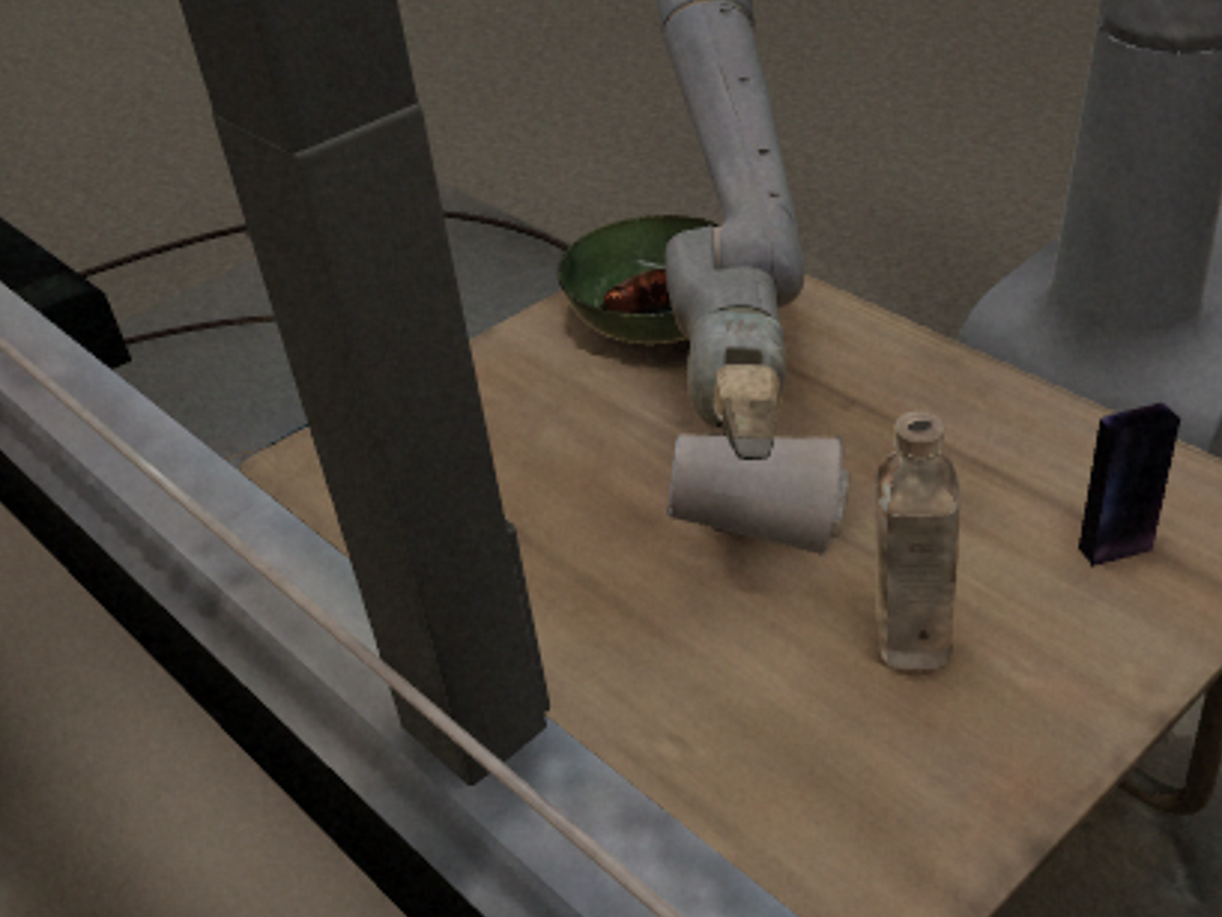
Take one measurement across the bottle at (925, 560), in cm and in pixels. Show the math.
True span ≈ 5.8 cm
Edges: (876, 560), (959, 560)
Apparent span = 959 - 876 = 83 px
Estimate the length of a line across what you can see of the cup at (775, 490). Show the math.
True span ≈ 12.4 cm
Edges: (672, 477), (839, 498)
Apparent span = √((839 - 672)² + (498 - 477)²) = 168 px
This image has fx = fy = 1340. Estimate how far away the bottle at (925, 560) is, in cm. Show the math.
Distance from the camera = focal length × true span / apparent span = 1340 × 5.8 / 83 = 93.6 cm
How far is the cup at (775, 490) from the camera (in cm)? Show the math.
Distance from the camera = focal length × true span / apparent span = 1340 × 12.4 / 168 = 98.9 cm
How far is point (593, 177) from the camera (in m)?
2.648
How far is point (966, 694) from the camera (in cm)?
100.1
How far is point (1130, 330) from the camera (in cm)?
155.5
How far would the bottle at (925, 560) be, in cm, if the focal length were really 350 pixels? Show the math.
Distance from the camera = focal length × true span / apparent span = 350 × 5.8 / 83 = 24.5 cm
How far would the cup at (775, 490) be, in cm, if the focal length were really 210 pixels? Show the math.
Distance from the camera = focal length × true span / apparent span = 210 × 12.4 / 168 = 15.5 cm
